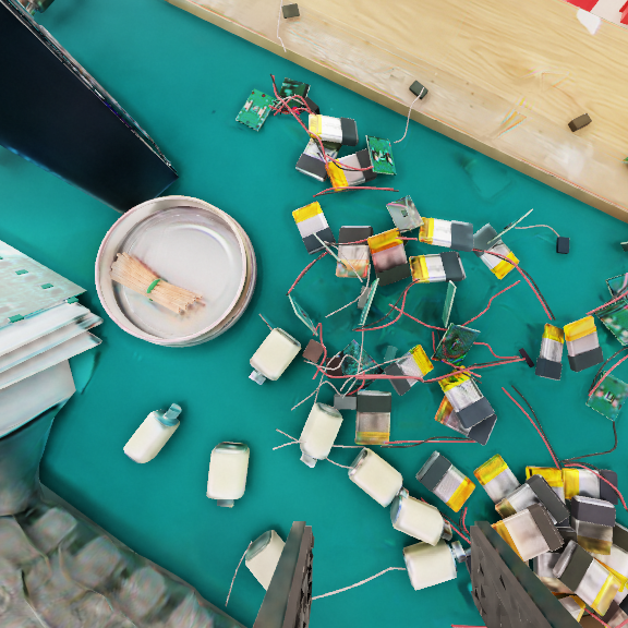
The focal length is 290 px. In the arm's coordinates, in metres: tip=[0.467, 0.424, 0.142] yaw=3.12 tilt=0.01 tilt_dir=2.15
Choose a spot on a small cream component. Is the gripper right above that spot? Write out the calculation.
Small cream component: pixel (268, 546)
Where the gripper would land: (370, 467)
Error right in the picture ~ -0.055 m
Error up in the picture ~ -0.040 m
Picture right, in the arm's axes = (cos(yaw), sin(yaw)) = (cos(3.12), sin(3.12)) = (-1.000, 0.022)
Picture up, in the arm's axes = (-sin(yaw), cos(yaw)) = (-0.022, -1.000)
Move = error right * picture right + error up * picture up = -0.055 * (-1.000, 0.022) + (-0.040) * (-0.022, -1.000) = (0.056, 0.039) m
New position = tip + move = (0.467, 0.424) + (0.056, 0.039) = (0.523, 0.463) m
Length of the move = sqrt(0.056**2 + 0.039**2) = 0.068 m
Lined up (within 0.02 m)? 0.068 >= 0.02, so no
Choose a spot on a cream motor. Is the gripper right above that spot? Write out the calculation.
Cream motor: pixel (233, 485)
Where the gripper would land: (370, 467)
Error right in the picture ~ -0.076 m
Error up in the picture ~ -0.010 m
Picture right, in the arm's axes = (cos(yaw), sin(yaw)) = (cos(3.12), sin(3.12)) = (-1.000, 0.022)
Picture up, in the arm's axes = (-sin(yaw), cos(yaw)) = (-0.022, -1.000)
Move = error right * picture right + error up * picture up = -0.076 * (-1.000, 0.022) + (-0.010) * (-0.022, -1.000) = (0.076, 0.008) m
New position = tip + move = (0.467, 0.424) + (0.076, 0.008) = (0.543, 0.432) m
Length of the move = sqrt(0.076**2 + 0.008**2) = 0.076 m
Lined up (within 0.02 m)? 0.076 >= 0.02, so no
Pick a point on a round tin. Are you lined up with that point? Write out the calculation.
Round tin: pixel (164, 258)
Where the gripper would land: (370, 467)
Error right in the picture ~ -0.128 m
Error up in the picture ~ 0.122 m
Picture right, in the arm's axes = (cos(yaw), sin(yaw)) = (cos(3.12), sin(3.12)) = (-1.000, 0.022)
Picture up, in the arm's axes = (-sin(yaw), cos(yaw)) = (-0.022, -1.000)
Move = error right * picture right + error up * picture up = -0.128 * (-1.000, 0.022) + 0.122 * (-0.022, -1.000) = (0.125, -0.125) m
New position = tip + move = (0.467, 0.424) + (0.125, -0.125) = (0.592, 0.299) m
Length of the move = sqrt(0.125**2 + (-0.125)**2) = 0.177 m
Lined up (within 0.02 m)? 0.177 >= 0.02, so no
